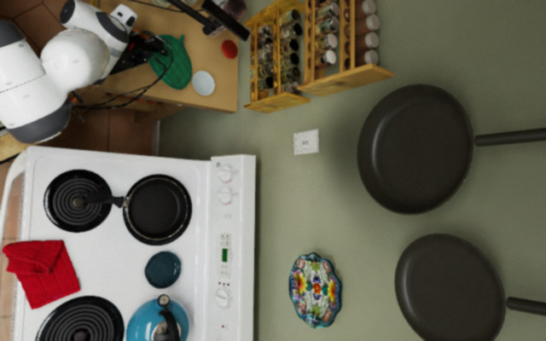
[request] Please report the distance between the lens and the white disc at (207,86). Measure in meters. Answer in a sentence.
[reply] The depth is 1.51 metres.
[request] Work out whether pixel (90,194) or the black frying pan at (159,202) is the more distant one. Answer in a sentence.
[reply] The farther one is the black frying pan at (159,202).
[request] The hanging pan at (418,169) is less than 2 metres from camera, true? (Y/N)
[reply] Y.
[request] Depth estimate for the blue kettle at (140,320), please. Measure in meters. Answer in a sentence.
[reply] It's roughly 1.21 metres from the lens.
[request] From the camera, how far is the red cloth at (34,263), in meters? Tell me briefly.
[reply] 1.11 metres, roughly.
